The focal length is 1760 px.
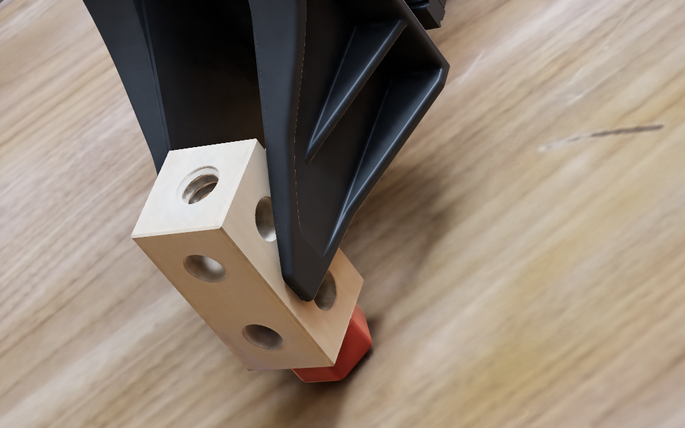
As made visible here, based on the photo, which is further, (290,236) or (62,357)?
(62,357)

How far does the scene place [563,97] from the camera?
517 mm

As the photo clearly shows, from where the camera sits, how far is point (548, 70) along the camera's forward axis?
528 millimetres

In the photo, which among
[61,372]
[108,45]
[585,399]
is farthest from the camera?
[61,372]

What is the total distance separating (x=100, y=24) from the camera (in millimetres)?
479

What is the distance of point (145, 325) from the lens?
551 millimetres

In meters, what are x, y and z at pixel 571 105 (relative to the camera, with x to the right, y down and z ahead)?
(0.067, -0.032, 0.514)

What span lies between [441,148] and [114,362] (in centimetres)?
12.2

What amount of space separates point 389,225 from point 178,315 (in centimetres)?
7.4

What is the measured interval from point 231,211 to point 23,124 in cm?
23.2

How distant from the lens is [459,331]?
1.584ft

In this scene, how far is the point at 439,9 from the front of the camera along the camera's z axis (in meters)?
0.496

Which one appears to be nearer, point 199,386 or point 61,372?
point 199,386

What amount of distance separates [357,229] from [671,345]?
11.8 centimetres

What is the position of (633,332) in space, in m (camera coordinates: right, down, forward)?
(0.075, 0.030, 0.452)

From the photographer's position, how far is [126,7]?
18.61 inches

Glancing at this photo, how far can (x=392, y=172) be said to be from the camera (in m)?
0.535
